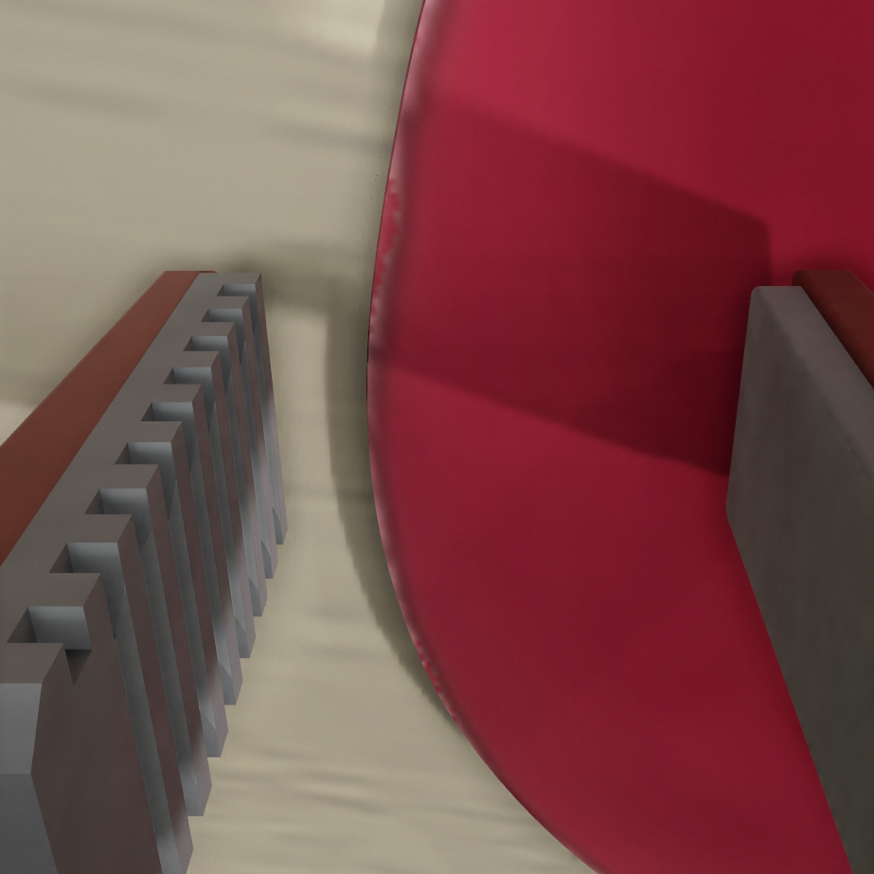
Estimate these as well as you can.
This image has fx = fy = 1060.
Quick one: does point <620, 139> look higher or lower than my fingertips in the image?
Higher
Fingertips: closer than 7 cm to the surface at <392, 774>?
Yes
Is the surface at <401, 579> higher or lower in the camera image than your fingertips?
Lower
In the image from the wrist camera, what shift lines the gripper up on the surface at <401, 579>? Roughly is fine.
1 cm left and 2 cm down
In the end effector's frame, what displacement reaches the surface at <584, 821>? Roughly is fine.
1 cm right, 5 cm down and 1 cm forward
